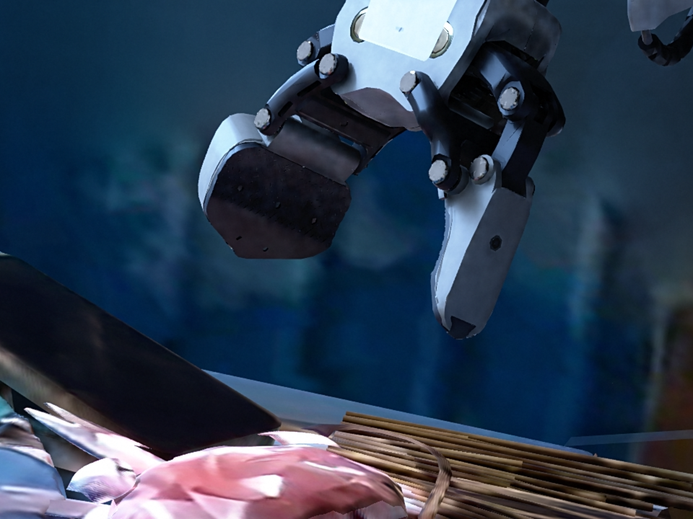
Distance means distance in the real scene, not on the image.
The distance separating the spot at pixel [504, 349] and the spot at pixel [187, 262] is roughly 0.2 meters.
The spot at pixel [187, 262] appears at a camera distance of 1.3 meters.
In camera coordinates, the spot at pixel [409, 404] has a depth of 1.3 meters.
The spot at pixel [21, 176] lies at roughly 1.4 meters from the camera.
The distance of the spot at pixel [21, 176] from the spot at pixel [568, 264] is about 0.4 meters.
Taking depth into account, the spot at pixel [409, 404] and the spot at pixel [531, 466] are 0.5 meters apart.
